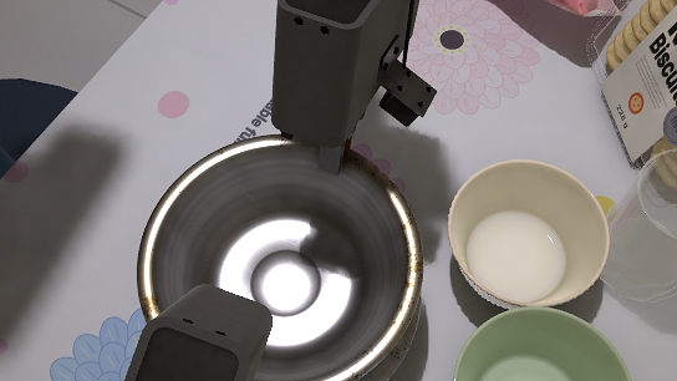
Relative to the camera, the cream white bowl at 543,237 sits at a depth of 61 cm.
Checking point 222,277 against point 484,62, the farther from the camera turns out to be point 484,62.
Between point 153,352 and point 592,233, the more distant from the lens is point 592,233.
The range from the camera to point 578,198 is 58 cm.
